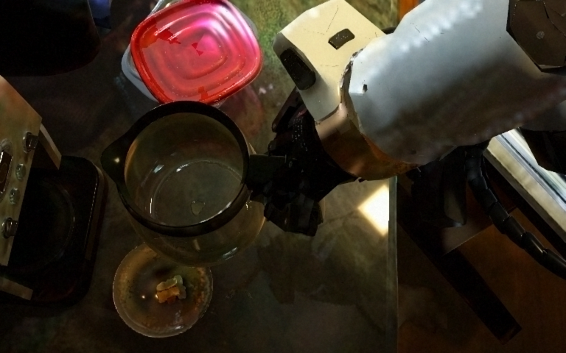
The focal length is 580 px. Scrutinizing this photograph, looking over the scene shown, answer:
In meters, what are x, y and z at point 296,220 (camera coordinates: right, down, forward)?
(0.011, 0.036, 0.473)

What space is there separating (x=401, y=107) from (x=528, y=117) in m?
0.066

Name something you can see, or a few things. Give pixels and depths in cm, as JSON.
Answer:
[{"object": "clear glass container", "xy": [207, 220], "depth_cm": 52.6}]

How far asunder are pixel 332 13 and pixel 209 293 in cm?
43.5

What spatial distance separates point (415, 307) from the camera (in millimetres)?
1657

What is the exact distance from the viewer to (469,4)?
0.279m

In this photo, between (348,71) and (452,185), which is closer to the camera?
(348,71)

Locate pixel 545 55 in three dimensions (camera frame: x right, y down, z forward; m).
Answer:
(0.120, -0.055, 0.266)

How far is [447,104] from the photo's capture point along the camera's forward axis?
0.994 ft

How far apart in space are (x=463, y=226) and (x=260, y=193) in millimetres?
845

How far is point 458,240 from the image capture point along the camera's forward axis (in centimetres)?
135.1

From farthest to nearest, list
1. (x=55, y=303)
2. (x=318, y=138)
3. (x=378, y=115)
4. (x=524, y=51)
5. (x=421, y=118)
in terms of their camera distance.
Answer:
1. (x=55, y=303)
2. (x=318, y=138)
3. (x=378, y=115)
4. (x=421, y=118)
5. (x=524, y=51)

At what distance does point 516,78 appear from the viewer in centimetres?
27.4

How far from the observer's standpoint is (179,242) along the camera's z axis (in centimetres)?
56.1

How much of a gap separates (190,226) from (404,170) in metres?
0.217

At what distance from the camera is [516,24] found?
265 millimetres

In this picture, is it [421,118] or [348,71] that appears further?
[348,71]

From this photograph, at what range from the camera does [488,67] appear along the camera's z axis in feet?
0.908
